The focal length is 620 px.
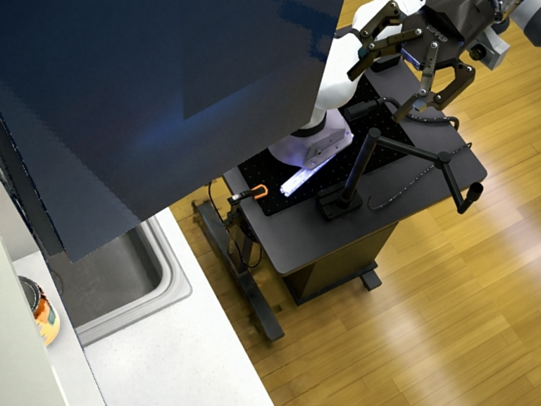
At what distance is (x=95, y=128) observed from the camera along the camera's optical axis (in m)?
0.654

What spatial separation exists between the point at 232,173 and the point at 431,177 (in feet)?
1.723

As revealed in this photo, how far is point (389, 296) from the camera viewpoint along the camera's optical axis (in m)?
2.428

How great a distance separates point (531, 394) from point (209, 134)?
6.519 feet

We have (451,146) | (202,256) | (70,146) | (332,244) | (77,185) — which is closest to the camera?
(70,146)

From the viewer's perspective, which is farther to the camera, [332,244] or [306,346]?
[306,346]

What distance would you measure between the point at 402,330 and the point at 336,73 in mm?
1424

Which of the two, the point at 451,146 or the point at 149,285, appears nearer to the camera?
the point at 149,285

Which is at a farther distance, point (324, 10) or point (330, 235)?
point (330, 235)

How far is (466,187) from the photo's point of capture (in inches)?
64.31

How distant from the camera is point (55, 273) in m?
1.578

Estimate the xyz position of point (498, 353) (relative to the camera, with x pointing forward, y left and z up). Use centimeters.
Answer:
(236.7, -87.2, -57.5)

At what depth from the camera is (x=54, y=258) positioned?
159.3 centimetres

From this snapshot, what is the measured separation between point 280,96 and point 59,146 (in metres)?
0.343

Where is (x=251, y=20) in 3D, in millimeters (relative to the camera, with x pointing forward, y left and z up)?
(684, 21, 201)

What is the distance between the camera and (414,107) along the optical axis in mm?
742

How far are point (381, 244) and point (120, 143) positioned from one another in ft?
5.090

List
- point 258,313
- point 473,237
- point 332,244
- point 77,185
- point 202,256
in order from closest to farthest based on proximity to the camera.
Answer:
1. point 77,185
2. point 332,244
3. point 258,313
4. point 202,256
5. point 473,237

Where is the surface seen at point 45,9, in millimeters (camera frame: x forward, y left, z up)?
(490, 178, 153)

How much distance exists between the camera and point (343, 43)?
122.9cm

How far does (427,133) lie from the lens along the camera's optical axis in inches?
66.72

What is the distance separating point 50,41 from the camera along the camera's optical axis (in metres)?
0.519

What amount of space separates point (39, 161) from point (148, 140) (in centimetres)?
14.3
